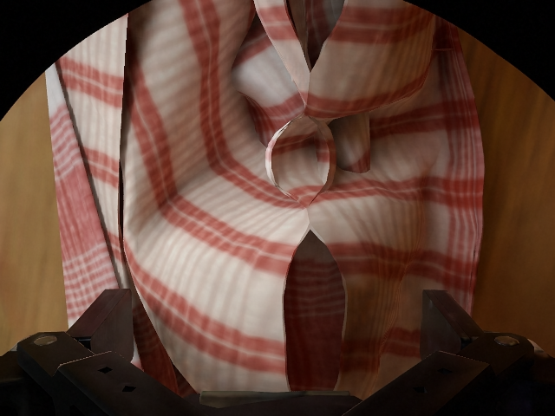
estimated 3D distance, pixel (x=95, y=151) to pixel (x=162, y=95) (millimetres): 29
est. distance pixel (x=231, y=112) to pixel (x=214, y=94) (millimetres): 16
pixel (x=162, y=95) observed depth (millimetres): 177
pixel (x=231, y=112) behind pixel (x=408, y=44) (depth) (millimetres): 39
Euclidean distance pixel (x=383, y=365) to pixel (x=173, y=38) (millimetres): 130
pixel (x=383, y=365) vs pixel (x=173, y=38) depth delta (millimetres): 38
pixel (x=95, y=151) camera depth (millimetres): 186
